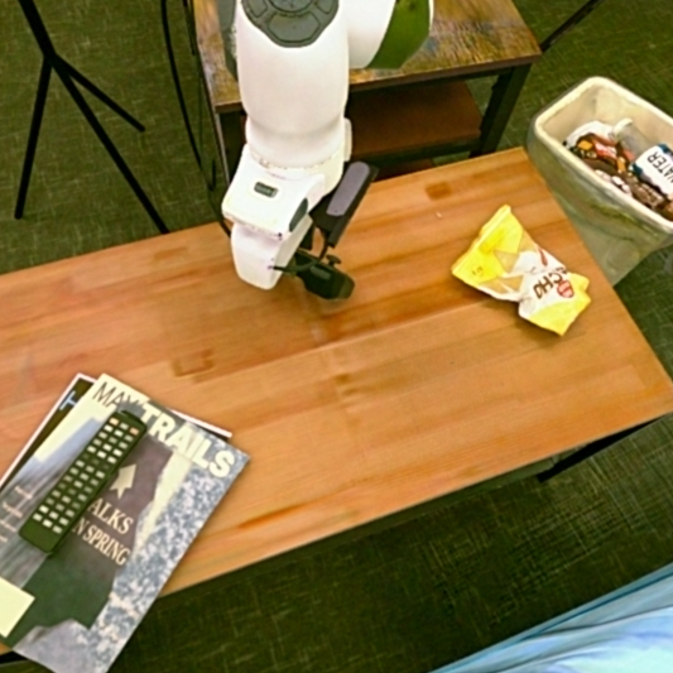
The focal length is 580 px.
Prompt: Say the depth of the chip bag @ (563, 294). (in centimetres) Answer in a sentence.
Response: From the viewpoint of this photo, the chip bag @ (563, 294) is 77.1 cm away.

Prompt: Taking 90 cm as the threshold, is the black remote control @ (124, 438) beyond it from the camera? Return a boolean.
Response: False

Prompt: the depth at the point at (186, 225) in centimetres? Tell me briefly.
Response: The point at (186, 225) sits 137.9 cm from the camera.

Prompt: which one closer to camera, the point at (363, 446) or the blue-grey magazine @ (90, 628)? Answer in a sentence.
Response: Of the point at (363, 446) and the blue-grey magazine @ (90, 628), the shallower in depth is the blue-grey magazine @ (90, 628).

